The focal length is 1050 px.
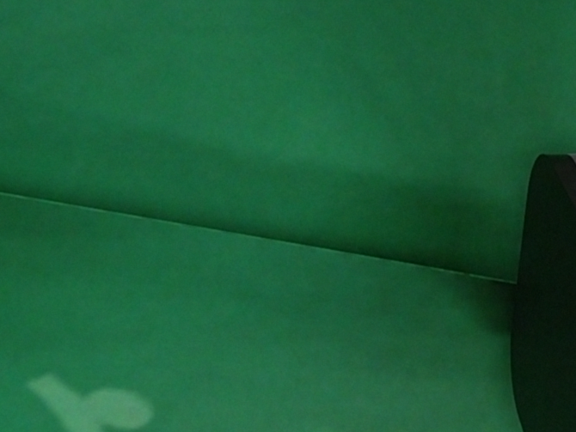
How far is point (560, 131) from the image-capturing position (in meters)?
0.09

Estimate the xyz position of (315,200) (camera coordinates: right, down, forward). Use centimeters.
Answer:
(0.2, -0.1, 8.8)

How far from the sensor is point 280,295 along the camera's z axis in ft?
0.27

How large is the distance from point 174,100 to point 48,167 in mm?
12

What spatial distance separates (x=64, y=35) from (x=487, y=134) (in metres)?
0.04

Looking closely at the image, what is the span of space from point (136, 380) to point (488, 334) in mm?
29

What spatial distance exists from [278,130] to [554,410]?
0.102 feet

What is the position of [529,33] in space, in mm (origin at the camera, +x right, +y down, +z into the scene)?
(19, -15, 84)

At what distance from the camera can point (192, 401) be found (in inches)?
3.51

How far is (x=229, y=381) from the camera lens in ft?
0.29

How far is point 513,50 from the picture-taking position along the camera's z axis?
8.4cm

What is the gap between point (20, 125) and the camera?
8.5 centimetres

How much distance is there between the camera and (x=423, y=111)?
0.09m

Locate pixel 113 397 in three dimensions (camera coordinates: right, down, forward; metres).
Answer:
(-0.015, 0.015, 0.089)

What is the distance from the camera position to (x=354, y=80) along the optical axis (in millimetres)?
84

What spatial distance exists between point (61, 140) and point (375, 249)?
28 millimetres

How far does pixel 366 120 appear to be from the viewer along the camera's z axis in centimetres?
8.6

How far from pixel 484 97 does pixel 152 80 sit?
1.06 inches
